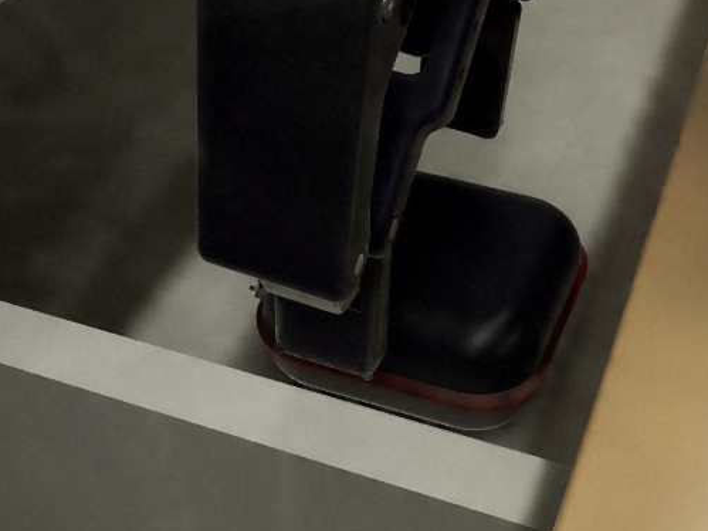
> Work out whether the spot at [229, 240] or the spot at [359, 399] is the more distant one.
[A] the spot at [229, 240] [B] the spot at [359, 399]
[B]
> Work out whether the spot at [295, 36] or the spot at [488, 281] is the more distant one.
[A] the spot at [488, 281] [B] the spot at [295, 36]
[A]
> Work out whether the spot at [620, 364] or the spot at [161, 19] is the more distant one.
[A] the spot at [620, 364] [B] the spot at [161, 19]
[B]
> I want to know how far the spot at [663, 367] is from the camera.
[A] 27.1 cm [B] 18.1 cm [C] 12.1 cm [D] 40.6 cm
[C]
